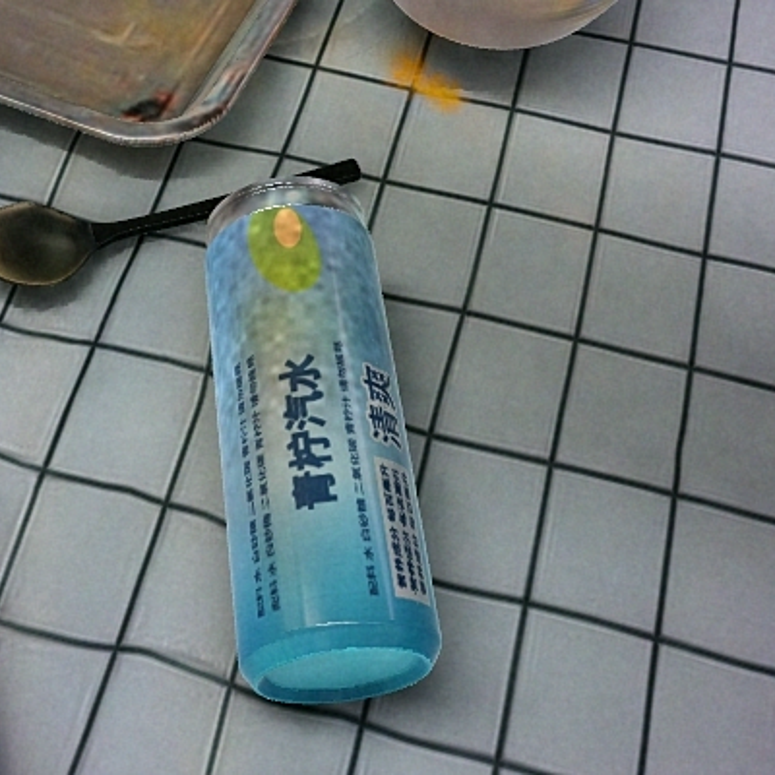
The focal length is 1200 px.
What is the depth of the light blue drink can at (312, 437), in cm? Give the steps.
True span ≈ 15.2 cm
Edge pixels: (280, 176), (346, 701)
Apparent span = √((346 − 280)² + (701 − 176)²) = 529 px
Depth = focal length × true span / apparent span = 1200 × 15.2 / 529 = 34.5 cm
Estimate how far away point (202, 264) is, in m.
0.407
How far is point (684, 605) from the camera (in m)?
0.350
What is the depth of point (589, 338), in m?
0.396
